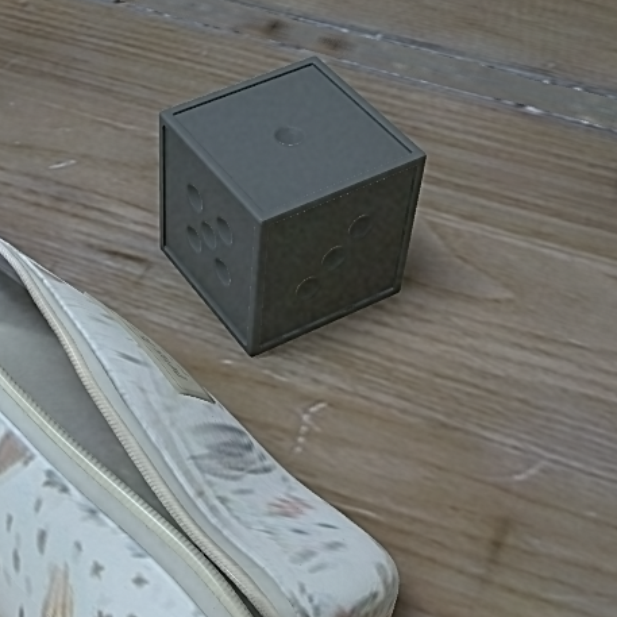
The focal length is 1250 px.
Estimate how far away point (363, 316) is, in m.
0.37
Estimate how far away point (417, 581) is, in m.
0.31
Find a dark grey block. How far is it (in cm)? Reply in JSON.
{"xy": [250, 216], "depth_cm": 32.4}
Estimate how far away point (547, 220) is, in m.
0.40
